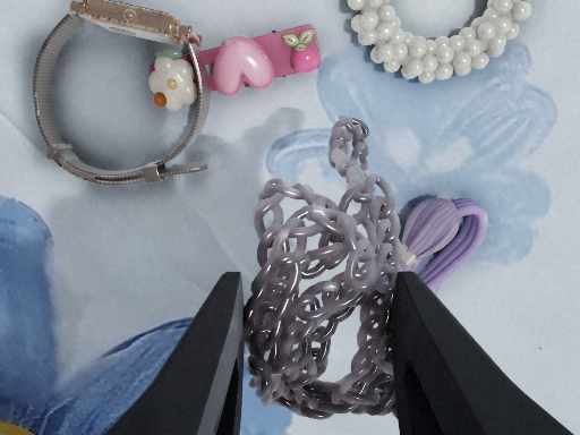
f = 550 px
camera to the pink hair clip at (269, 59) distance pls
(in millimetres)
around 190 mm
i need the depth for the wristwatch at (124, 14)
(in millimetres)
around 168 mm
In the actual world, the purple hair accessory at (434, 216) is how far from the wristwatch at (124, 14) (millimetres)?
around 126 mm
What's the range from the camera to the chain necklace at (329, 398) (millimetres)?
around 115 mm
